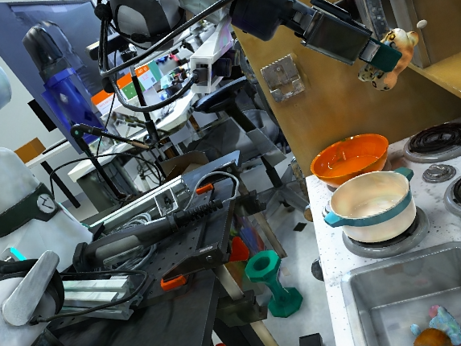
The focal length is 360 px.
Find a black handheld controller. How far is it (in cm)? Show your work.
Location: (117, 248)
Opposite edges: (72, 262), (203, 217)
Apparent span = √((203 - 72)² + (262 - 217)²) = 139 px
Actual span ≈ 22.4 cm
Depth = focal length × actual span / apparent span = 360 × 22.4 / 139 = 58.0 cm
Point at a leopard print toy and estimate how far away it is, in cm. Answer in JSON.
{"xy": [387, 83], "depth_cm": 37.0}
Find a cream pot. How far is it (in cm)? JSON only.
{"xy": [373, 217], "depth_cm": 53.3}
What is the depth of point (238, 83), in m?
1.43
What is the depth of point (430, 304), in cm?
53.2
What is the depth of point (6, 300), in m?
0.41
